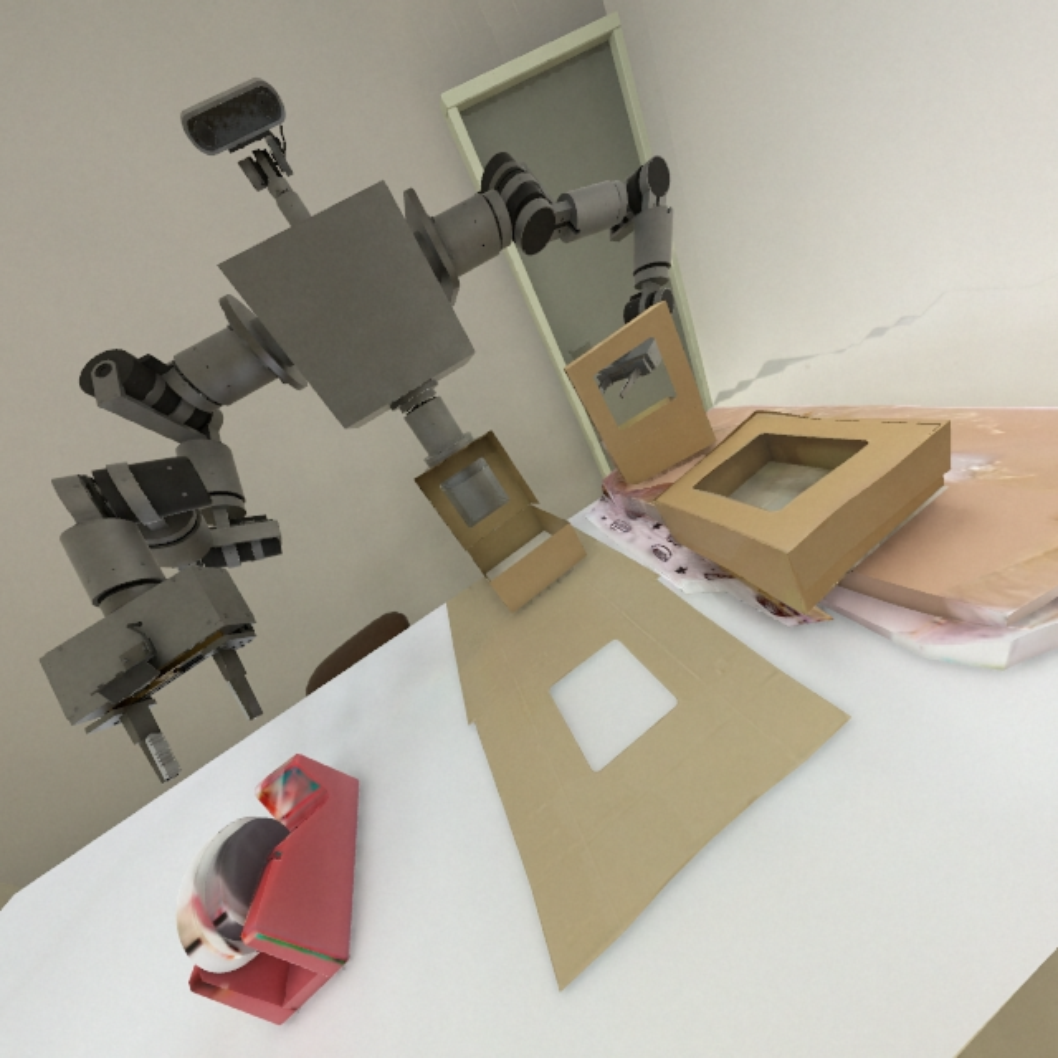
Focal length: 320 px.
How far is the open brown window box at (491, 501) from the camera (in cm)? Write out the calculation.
Actual size: about 29.5 cm
Endpoints: (455, 453), (552, 583)
Size in pixels = sqrt((552 - 455)^2 + (583 - 453)^2) = 162 px
Distance from the camera = focal length * actual size / size in pixels = 320 * 29.5 / 162 = 58.3 cm
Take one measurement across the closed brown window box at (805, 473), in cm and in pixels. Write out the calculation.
Actual size: about 18.9 cm
Endpoints: (752, 413), (874, 550)
Size in pixels = sqrt((874 - 752)^2 + (550 - 413)^2) = 183 px
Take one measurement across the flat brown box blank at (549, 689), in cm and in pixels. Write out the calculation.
Actual size: about 46.9 cm
Endpoints: (459, 593), (700, 849)
Size in pixels = sqrt((700 - 459)^2 + (849 - 593)^2) = 352 px
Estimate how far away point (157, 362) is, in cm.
55.9
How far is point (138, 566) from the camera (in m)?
0.331
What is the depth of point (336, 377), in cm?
62.1
